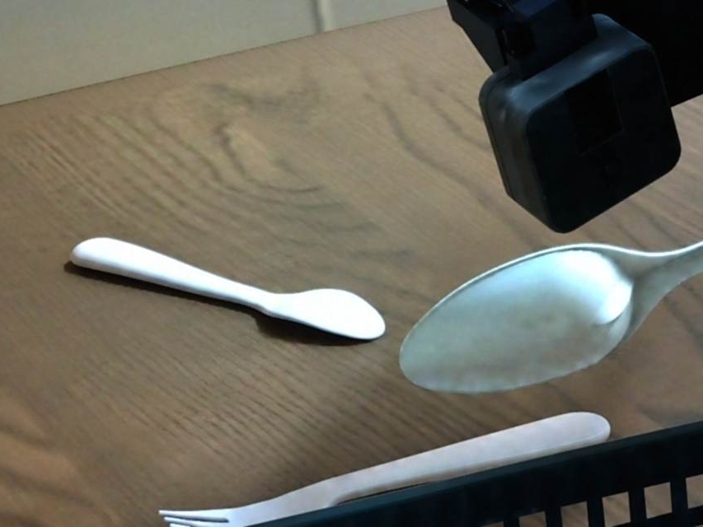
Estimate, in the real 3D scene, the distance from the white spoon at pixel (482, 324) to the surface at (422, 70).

About 69.2 centimetres.

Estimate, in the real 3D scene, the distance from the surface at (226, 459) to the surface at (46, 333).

About 14.3 centimetres.

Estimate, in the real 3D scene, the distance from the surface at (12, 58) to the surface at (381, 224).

About 26.2 centimetres.

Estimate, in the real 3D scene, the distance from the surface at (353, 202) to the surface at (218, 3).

About 22.3 centimetres.

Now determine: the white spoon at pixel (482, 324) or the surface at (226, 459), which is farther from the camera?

The surface at (226, 459).

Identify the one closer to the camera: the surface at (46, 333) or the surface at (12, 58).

The surface at (46, 333).

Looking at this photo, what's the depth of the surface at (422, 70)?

About 133.7 centimetres.

